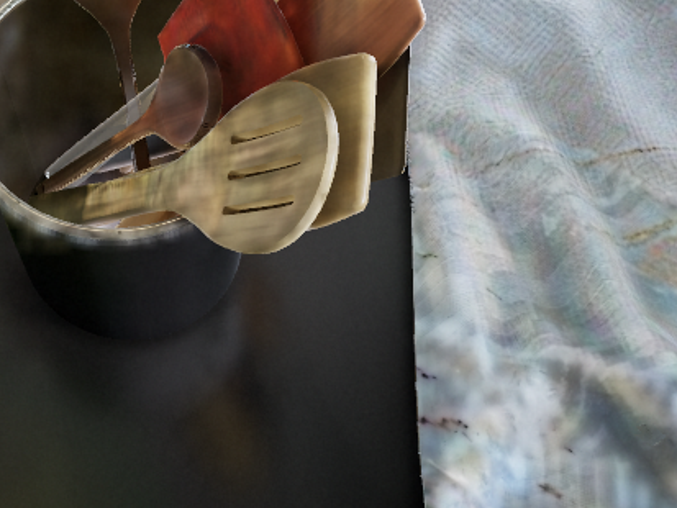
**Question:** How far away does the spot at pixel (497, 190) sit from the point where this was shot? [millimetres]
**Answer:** 634 mm

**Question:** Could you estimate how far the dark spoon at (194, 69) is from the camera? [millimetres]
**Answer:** 426 mm

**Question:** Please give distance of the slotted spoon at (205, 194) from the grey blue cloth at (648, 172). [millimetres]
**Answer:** 329 mm

